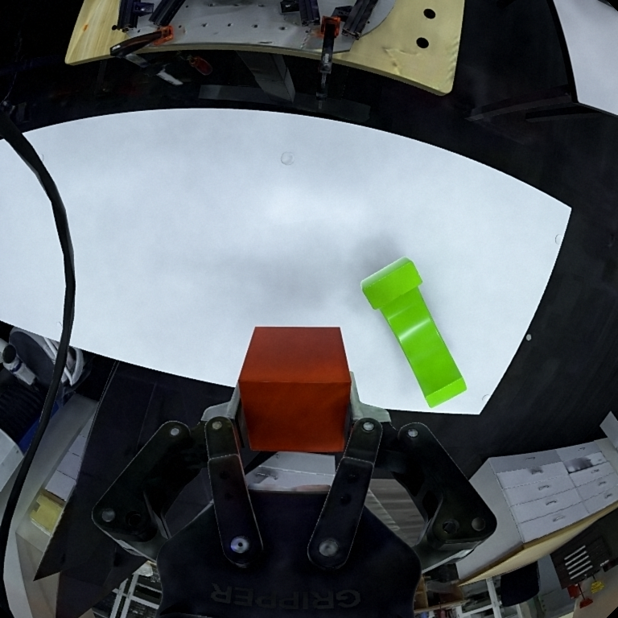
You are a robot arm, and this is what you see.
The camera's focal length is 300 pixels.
Is the spot at pixel <282, 40> less than 25 inches out from the lens? Reply YES or NO.
YES
Estimate depth: the spot at pixel <462, 186>. Measure in inches.
9.0 inches
Which object lies further away from the lens, the red cube block at <293, 381> or the green arch block at <385, 291>?
The green arch block
Tell me by how much the spot at pixel <545, 324> is farther from the camera than the spot at pixel <268, 90>. Measure in inches.
23.8 inches
checking depth order, the spot at pixel <79, 450> or the spot at pixel <479, 342> nearer the camera?
The spot at pixel <479, 342>
Range to the spot at pixel <254, 481>? Measure in inches.
53.3 inches
For the log: distance between the green arch block at <385, 291> and the red cube block at <293, 381>? Measure in inches.
4.1 inches
